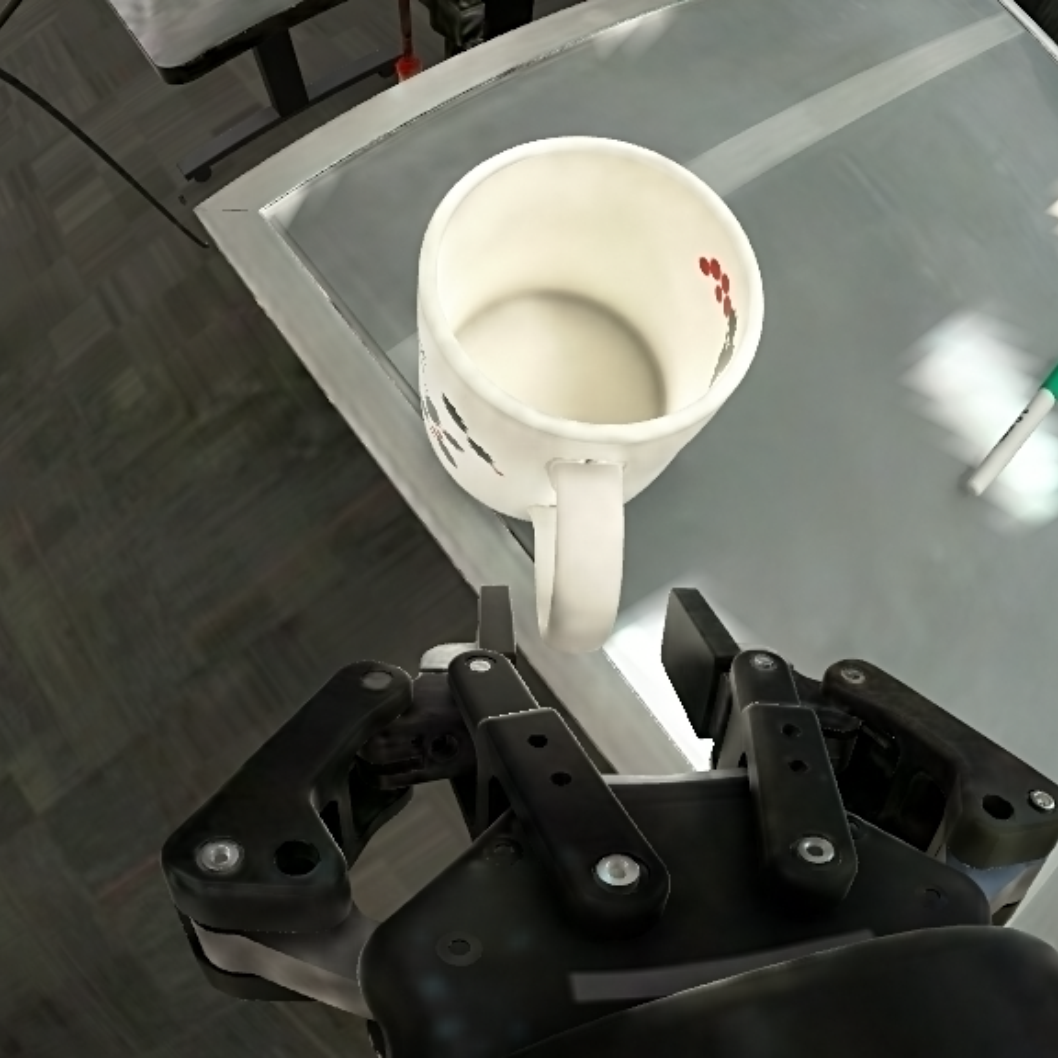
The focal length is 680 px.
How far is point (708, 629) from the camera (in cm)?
14.3
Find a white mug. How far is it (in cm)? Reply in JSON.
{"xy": [608, 353], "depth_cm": 25.7}
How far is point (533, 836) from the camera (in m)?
0.08
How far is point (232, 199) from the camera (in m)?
0.27
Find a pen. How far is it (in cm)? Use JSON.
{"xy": [1033, 414], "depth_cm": 25.9}
